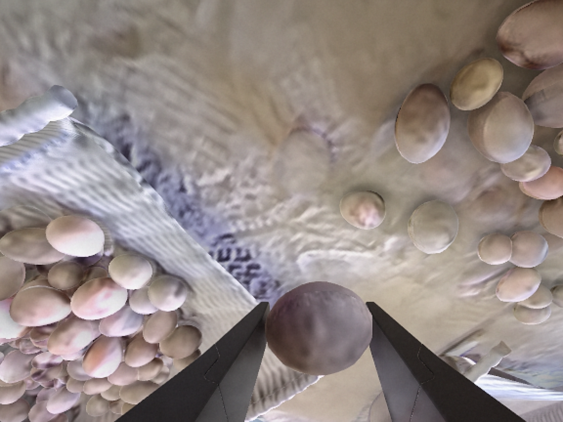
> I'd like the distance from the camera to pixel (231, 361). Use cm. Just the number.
8.4
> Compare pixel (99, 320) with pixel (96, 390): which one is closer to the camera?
pixel (99, 320)
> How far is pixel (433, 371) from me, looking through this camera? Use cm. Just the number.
7.1
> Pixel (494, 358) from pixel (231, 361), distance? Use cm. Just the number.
41.8
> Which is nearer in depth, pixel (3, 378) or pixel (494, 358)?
pixel (494, 358)
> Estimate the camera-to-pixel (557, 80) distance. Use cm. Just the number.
13.9
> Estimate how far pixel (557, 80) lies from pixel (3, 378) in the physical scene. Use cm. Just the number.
63.9
